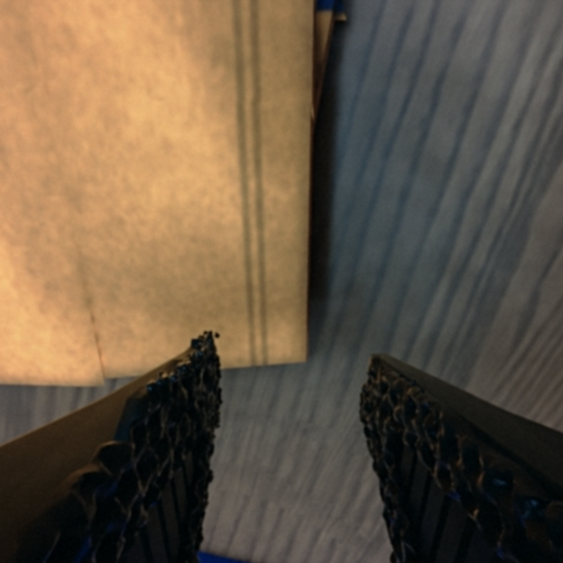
Order pixel column 451, row 170 and pixel column 537, row 395 by distance to the camera: which is closest?
pixel column 451, row 170
Order pixel column 410, row 366 and pixel column 214, row 212 by distance to the camera: which is closest?
pixel column 410, row 366
depth of pixel column 547, row 10
(Unit: metres)
0.096 m
Is the separation between pixel column 82, row 311 and the camera under 0.054 m? Answer yes or no.
no
distance pixel column 214, row 212 and pixel column 82, row 311
(Unit: metres)
0.049 m
